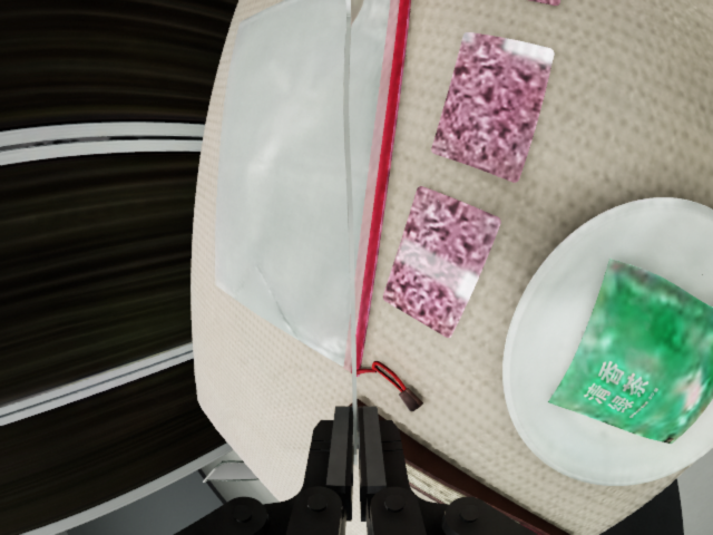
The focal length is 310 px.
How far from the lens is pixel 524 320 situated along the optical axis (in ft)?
0.486

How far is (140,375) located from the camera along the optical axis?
0.639 metres

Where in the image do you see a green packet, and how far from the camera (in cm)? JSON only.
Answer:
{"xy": [630, 377], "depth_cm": 10.8}

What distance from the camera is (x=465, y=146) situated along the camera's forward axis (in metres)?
0.166

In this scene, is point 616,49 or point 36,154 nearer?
point 616,49

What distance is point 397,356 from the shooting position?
22.9 centimetres

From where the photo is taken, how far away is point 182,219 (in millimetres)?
597

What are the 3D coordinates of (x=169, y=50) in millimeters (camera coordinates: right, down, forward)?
(-372, -432, 426)

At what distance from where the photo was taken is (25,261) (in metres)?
0.330

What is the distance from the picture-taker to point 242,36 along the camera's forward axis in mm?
272

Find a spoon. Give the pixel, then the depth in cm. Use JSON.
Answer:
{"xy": [354, 9], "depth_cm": 6.2}

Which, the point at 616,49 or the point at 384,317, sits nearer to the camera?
the point at 616,49

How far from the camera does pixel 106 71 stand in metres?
0.341

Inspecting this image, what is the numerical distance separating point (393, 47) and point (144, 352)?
33.12 inches

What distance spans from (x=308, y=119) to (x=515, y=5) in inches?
7.13

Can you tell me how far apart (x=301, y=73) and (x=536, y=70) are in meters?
0.190

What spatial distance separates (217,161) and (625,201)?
397 millimetres

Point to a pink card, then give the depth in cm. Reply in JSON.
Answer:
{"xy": [426, 275], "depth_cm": 19.9}

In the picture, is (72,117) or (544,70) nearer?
(544,70)

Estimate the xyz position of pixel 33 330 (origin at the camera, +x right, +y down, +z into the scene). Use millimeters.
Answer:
(-674, 131, 379)
